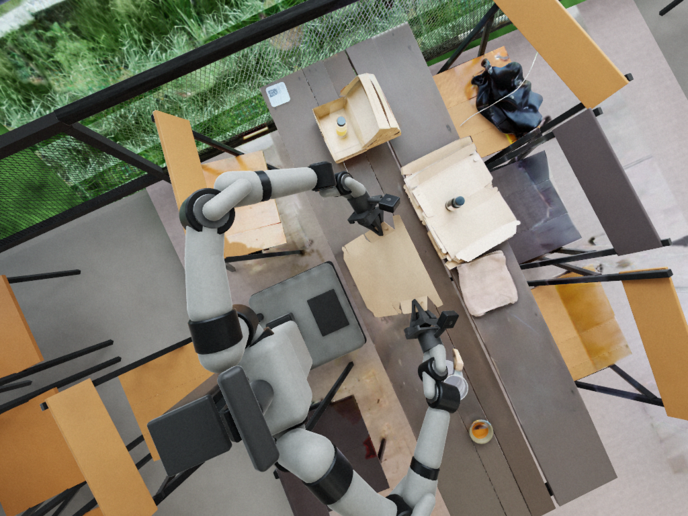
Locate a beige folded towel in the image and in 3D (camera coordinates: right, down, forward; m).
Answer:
(482, 283), at (0.490, 0.089, 1.136)

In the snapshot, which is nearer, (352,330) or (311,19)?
(311,19)

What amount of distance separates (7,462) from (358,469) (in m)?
1.52

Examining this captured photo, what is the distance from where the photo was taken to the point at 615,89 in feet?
3.33

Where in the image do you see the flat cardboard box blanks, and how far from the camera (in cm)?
[458,171], 114.7 cm

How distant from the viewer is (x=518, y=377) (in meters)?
1.14

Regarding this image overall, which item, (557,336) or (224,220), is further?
(557,336)

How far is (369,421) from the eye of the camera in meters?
1.80

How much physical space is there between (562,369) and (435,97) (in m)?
1.08

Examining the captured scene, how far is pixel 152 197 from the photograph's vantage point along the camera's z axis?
72.87 inches

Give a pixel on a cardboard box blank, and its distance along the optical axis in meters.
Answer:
[393, 273], 0.948 meters

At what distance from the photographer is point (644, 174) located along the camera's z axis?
1825 mm

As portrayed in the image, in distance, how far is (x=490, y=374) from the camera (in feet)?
3.76

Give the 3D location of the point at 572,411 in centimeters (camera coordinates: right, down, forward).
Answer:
(81.0, 54.4, 113.9)

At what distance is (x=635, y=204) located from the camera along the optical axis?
1005 millimetres

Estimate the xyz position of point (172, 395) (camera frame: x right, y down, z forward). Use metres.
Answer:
(-0.746, 0.597, 1.399)

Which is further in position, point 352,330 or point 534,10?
point 352,330

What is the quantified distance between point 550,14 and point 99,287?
7.896ft

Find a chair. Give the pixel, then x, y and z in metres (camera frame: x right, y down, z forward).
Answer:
[590,335], at (1.065, 0.335, 1.388)

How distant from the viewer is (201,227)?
579 mm

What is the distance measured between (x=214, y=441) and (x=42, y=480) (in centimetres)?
146.2
